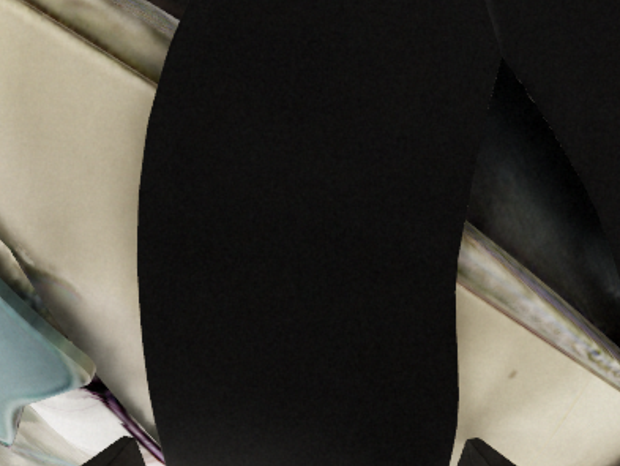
Input: Camera-to-point 481,436 range (centimetres)?
Output: 9.2
Input: Please tell me the depth of point 74,447 as seen from the camera. In centimetres, please.
Output: 9.0
Input: Point 410,357 is how far from the camera (centimetres)?
Output: 6.3
Input: Estimate depth: point 48,214. In centimetres, please.
Output: 6.0
Input: Between point 582,357 and point 526,319, how far is it (centimetres)?
Output: 2.8
Input: Tell me the distance from the viewpoint to point 582,357. In centimetres, please.
Output: 8.3
Input: How long would a straight line from point 48,214 to point 387,258 be (centimetres)?
Output: 5.5
